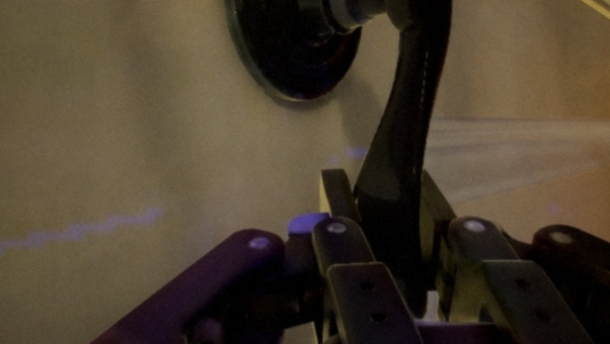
In camera coordinates, the spot at <177, 128> has a depth of 15.2 centimetres.
Measured point to point, the spot at <177, 128> and the spot at <555, 296> are 10.6 centimetres apart.
As the crow flies, the spot at <86, 74> to the spot at <276, 191> is 7.8 centimetres.
Judging by eye, the spot at <276, 191> is 18.5 centimetres from the camera.
From the lens, the spot at <86, 74> is about 13.0 centimetres away.
